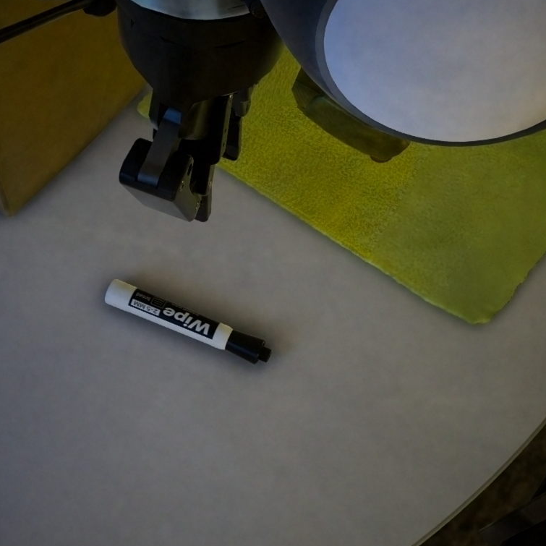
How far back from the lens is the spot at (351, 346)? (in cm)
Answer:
66.0 cm or so.
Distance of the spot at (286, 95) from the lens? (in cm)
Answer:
74.5 cm, roughly.
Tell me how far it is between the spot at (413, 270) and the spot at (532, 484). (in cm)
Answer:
Around 80.4 cm, point to point.
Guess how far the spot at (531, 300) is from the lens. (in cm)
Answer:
68.8 cm from the camera.
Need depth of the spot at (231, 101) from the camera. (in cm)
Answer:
Looks like 42.3 cm.
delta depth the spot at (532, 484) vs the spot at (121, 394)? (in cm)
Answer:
Depth difference is 74.0 cm.
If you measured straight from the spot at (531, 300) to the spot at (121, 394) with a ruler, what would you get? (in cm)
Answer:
Roughly 30.8 cm in a straight line.
